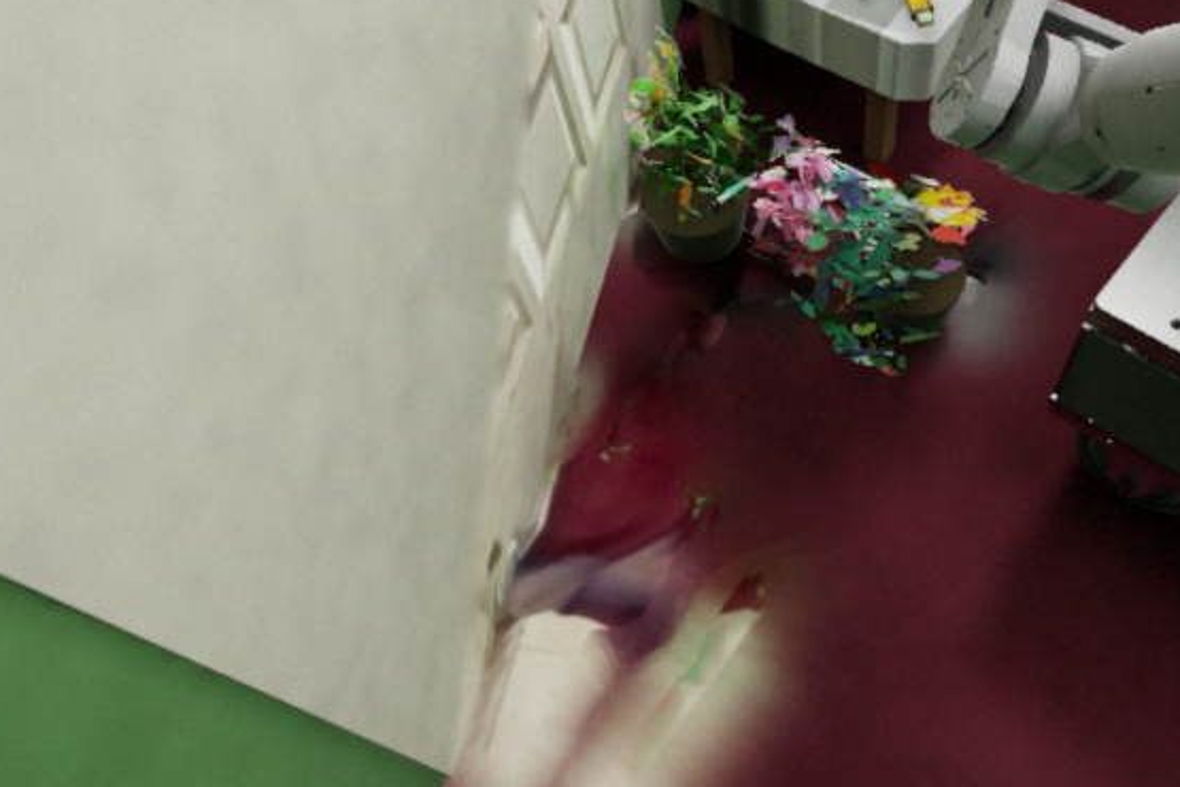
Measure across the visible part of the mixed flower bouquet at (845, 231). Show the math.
Real span ≈ 20.3 cm
Opposite edges: (810, 315), (874, 164)
Apparent span = √((874 - 810)² + (315 - 164)²) = 164 px
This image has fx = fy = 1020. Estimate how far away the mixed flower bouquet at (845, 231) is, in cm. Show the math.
Depth = focal length × real span / apparent span = 1020 × 20.3 / 164 = 126.3 cm
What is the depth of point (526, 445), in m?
1.169
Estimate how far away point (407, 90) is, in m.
0.792
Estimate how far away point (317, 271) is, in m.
0.708
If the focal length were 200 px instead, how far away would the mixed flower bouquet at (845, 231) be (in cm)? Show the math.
Depth = focal length × real span / apparent span = 200 × 20.3 / 164 = 24.8 cm
